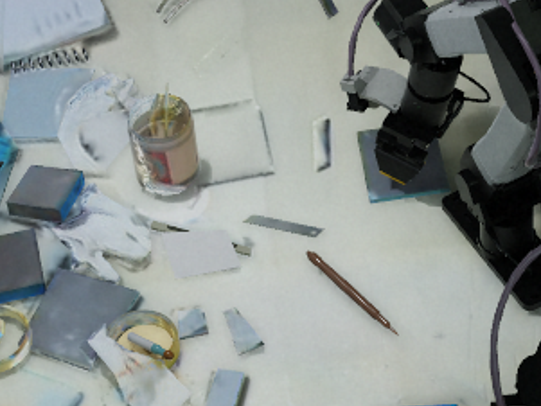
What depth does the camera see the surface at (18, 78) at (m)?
around 3.10 m
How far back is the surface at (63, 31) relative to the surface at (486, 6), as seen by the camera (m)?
around 0.56 m
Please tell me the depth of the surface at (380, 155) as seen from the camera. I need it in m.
around 2.87 m
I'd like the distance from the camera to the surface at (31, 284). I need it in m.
around 2.84 m
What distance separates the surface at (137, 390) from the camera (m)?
around 2.73 m
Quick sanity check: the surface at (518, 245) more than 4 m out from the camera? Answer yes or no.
no
